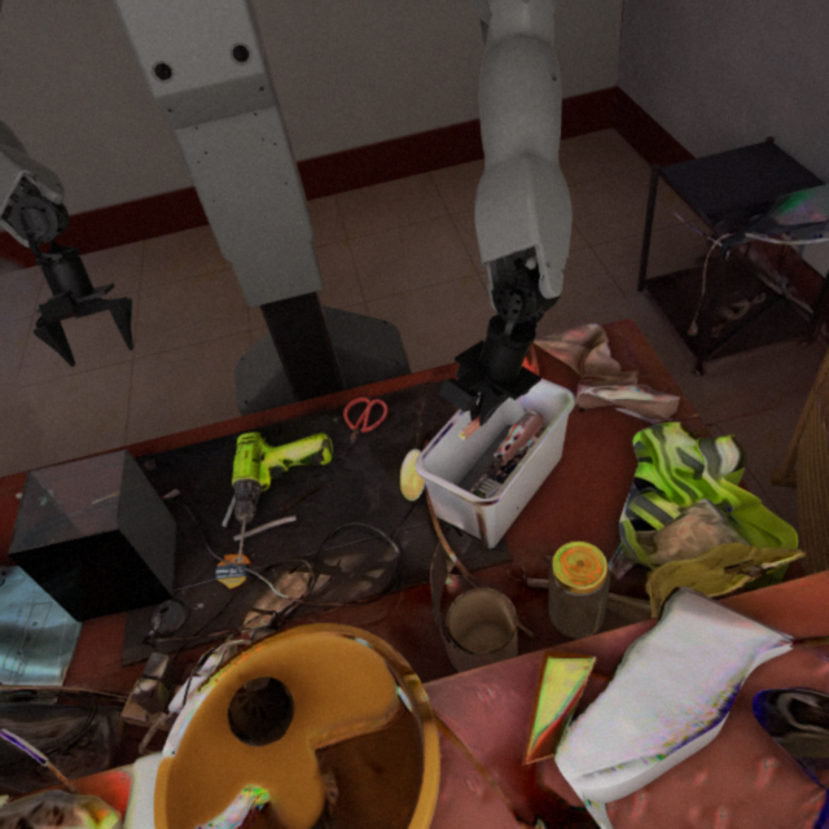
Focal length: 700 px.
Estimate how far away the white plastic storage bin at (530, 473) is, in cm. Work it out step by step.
Physical size ~ 27.4 cm
Edges: (441, 521), (546, 381)
Apparent size = sqrt((546 - 441)**2 + (521 - 381)**2) = 175 px
Depth = focal length * physical size / apparent size = 700 * 27.4 / 175 = 109.6 cm
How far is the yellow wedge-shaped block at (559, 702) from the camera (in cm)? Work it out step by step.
Physical size ~ 10.7 cm
Edges: (549, 757), (570, 652)
Apparent size = sqrt((570 - 549)**2 + (757 - 652)**2) = 107 px
Depth = focal length * physical size / apparent size = 700 * 10.7 / 107 = 70.0 cm
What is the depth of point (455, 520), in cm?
107.3
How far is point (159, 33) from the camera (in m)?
1.024
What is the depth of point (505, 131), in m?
0.861
